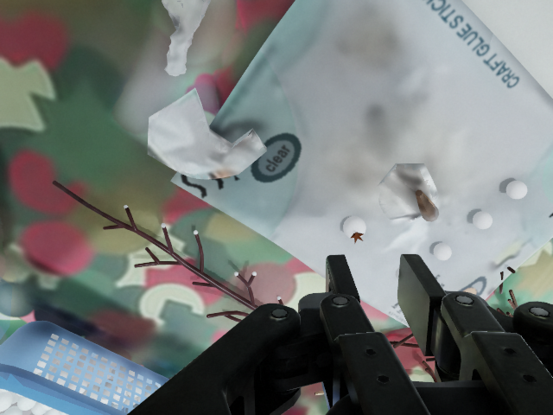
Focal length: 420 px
Quick check: how far is the stick located at column 432, row 213 from the foam ball located at column 518, row 191? (in millimeters) Estimated: 55 millimetres.
depth of pixel column 81, row 355
(in millimeters) Looks like 258 millimetres.
Looking at this photo, what's the depth of the white ball located at column 352, row 225? (in millimeters) 226 millimetres from the camera.
depth from camera for the crumpled white scrap located at column 171, row 126
(in millimeters) Roughly 199 millimetres from the viewpoint.
Tell me how far into the scene the stick located at column 432, row 213 sits, measured from the camera. (in millimeters) It's about 205 millimetres away.
100 millimetres — is the foam ball located at column 518, row 191 closer than that to the camera? No.
Depth of the blue plastic basket located at column 65, row 400 from the viewer? (in millimeters) Its depth is about 203 millimetres.
So how far away from us is pixel column 419, row 100 in this picture? (in millimeters) Depth: 203 millimetres.
